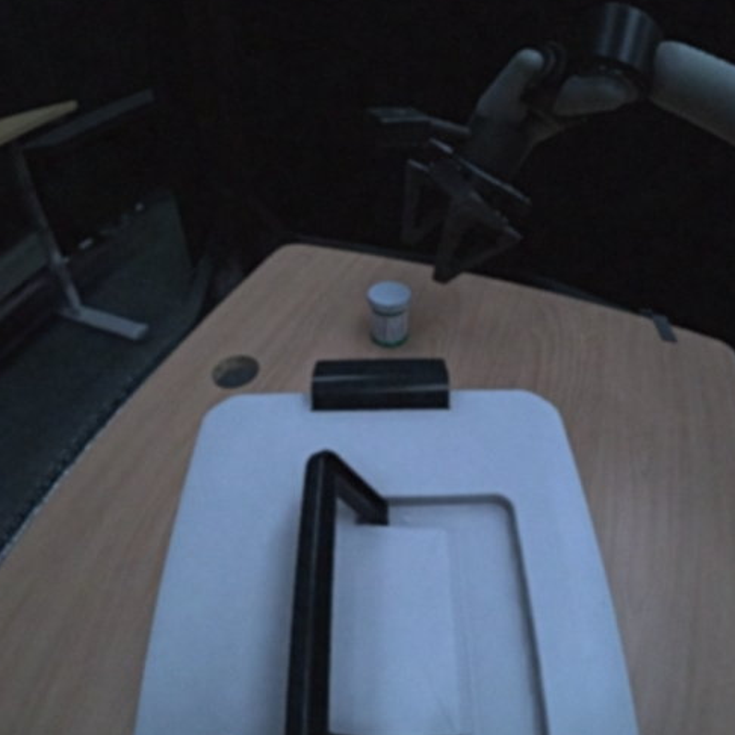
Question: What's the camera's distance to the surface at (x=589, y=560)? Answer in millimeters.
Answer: 170

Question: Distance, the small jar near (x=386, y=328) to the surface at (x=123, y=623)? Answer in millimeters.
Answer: 343

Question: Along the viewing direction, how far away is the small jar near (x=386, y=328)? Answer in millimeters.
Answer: 478

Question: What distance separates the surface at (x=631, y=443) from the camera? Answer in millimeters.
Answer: 391

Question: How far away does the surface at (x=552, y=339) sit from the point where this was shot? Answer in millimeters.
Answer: 498

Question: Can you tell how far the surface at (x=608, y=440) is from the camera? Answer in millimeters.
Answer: 395

